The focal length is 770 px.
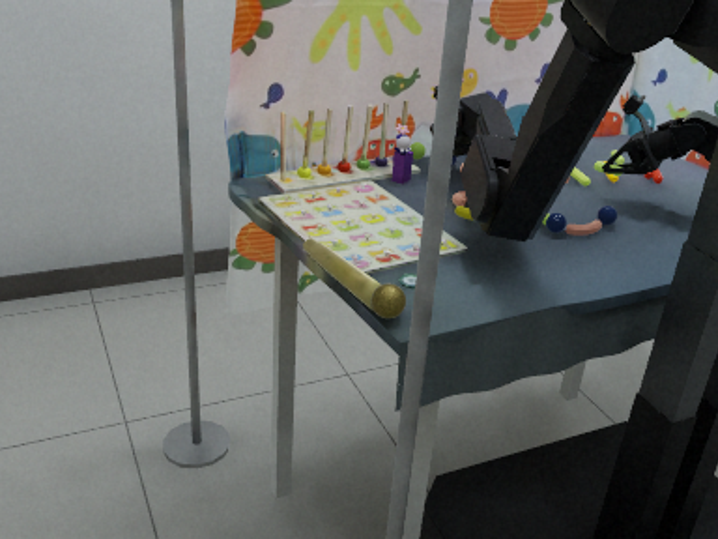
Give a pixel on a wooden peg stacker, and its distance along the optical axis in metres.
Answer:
[290, 178], 1.436 metres

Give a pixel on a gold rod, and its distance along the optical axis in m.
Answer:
(384, 300), 1.019 m

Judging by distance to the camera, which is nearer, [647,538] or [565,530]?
[647,538]

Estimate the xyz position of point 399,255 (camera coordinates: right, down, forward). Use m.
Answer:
(0.063, -0.022, 1.199)

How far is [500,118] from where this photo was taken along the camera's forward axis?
130.3cm

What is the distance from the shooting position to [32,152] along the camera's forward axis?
7.307 feet

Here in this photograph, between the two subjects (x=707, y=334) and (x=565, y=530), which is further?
(x=565, y=530)

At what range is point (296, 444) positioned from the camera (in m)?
1.901

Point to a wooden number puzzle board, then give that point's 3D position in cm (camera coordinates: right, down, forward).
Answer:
(389, 223), at (5.3, -7.8, 130.2)

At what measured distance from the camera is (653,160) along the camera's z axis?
1.375 meters

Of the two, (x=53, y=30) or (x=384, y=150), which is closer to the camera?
(x=384, y=150)

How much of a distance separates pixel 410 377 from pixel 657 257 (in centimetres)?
61.6

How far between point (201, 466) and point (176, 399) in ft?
0.881

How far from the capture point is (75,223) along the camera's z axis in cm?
237.4

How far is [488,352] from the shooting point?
1.079 metres

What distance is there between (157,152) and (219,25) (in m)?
0.426

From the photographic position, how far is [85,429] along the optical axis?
1.906 metres

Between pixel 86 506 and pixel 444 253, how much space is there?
1021 mm

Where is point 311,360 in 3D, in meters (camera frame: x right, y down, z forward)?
(-0.137, 0.261, 2.216)

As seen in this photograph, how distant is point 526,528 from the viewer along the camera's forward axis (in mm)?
1379
